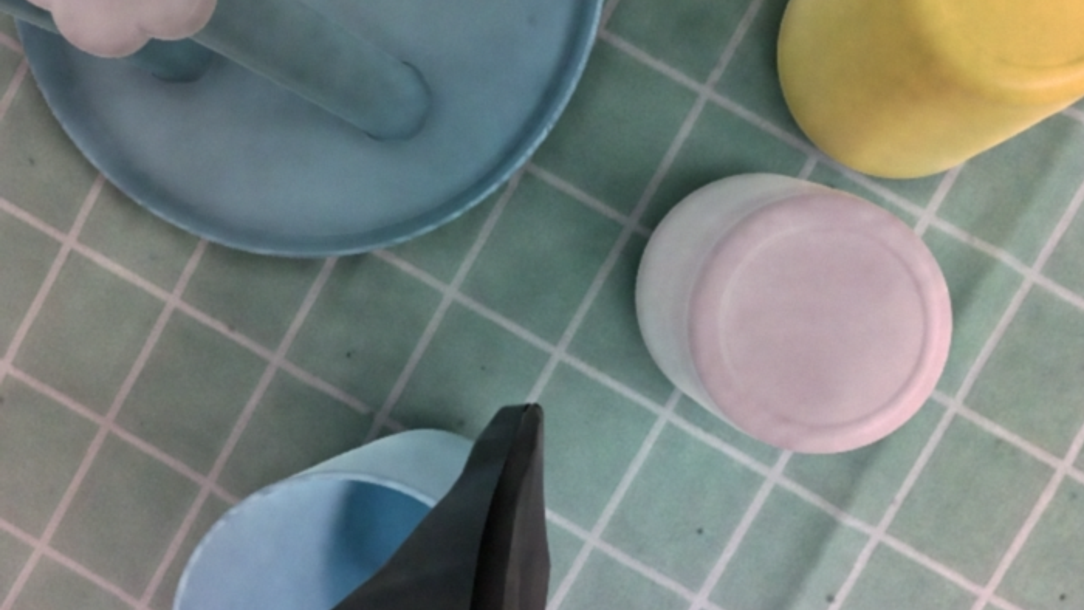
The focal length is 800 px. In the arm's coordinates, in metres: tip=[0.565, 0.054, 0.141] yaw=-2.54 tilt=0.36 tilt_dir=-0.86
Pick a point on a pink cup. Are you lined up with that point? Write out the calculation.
Pink cup: at (770, 284)
Going straight down, the gripper lands at: (808, 371)
Offset right in the image ≈ -0.008 m
Offset up in the image ≈ 0.019 m
Image right, in the arm's axes = (cos(yaw), sin(yaw)) = (cos(-2.54), sin(-2.54)) = (-0.824, -0.566)
Image up, in the arm's axes = (-sin(yaw), cos(yaw)) = (0.566, -0.824)
Move = offset right · image right + offset up · image up = -0.008 · (-0.824, -0.566) + 0.019 · (0.566, -0.824) = (0.017, -0.011) m
Goal = tip + move = (0.565, 0.054) + (0.017, -0.011) = (0.582, 0.043) m
Distance to move = √(0.017² + (-0.011)²) = 0.02025 m
Lined up (within 0.02 m)? 0.02025 ≥ 0.02, so no
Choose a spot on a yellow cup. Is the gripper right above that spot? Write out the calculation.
Yellow cup: at (950, 67)
Going straight down, the gripper lands at: (808, 371)
Offset right in the image ≈ 0.031 m
Offset up in the image ≈ 0.063 m
Image right, in the arm's axes = (cos(yaw), sin(yaw)) = (cos(-2.54), sin(-2.54)) = (-0.824, -0.566)
Image up, in the arm's axes = (-sin(yaw), cos(yaw)) = (0.566, -0.824)
Move = offset right · image right + offset up · image up = 0.031 · (-0.824, -0.566) + 0.063 · (0.566, -0.824) = (0.010, -0.069) m
Goal = tip + move = (0.565, 0.054) + (0.010, -0.069) = (0.575, -0.015) m
Distance to move = √(0.010² + (-0.069)²) = 0.070 m
Lined up (within 0.02 m)? 0.070 ≥ 0.02, so no
